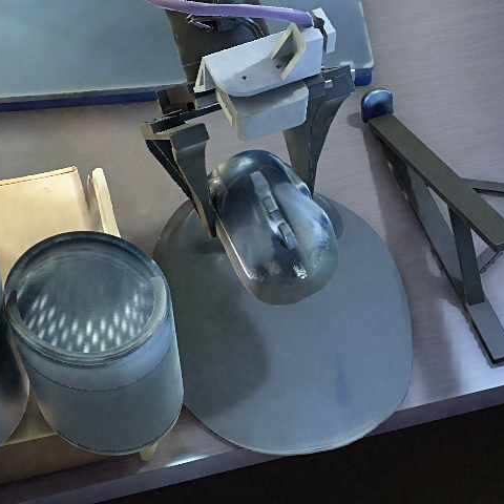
Prompt: Is the dark cylinder at (100, 365) or is the black laptop stand at (408, 156) the farther one from the camera?
Response: The black laptop stand

Prompt: Does a 21 centimetres opening suffice to grasp the dark cylinder at (100, 365) across its width? True or false?
Response: True

Prompt: Tell me the distance from the viewpoint to the computer mouse at (300, 240).
Response: Around 78.7 centimetres

Prompt: The dark cylinder at (100, 365): how long?
Response: Around 13.9 centimetres

